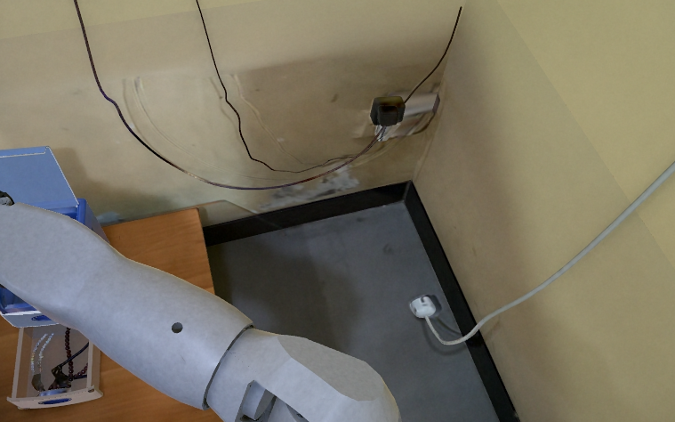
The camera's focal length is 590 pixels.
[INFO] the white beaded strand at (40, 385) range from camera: 0.986 m.
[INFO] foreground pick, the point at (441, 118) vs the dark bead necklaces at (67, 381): The dark bead necklaces at (67, 381).
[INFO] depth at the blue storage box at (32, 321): 0.965 m.
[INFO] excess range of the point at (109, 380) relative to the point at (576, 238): 0.145 m.
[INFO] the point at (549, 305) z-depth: 0.979 m.
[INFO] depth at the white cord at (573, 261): 0.828 m.
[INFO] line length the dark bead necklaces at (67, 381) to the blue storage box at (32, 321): 0.117 m.
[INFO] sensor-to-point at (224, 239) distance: 1.432 m.
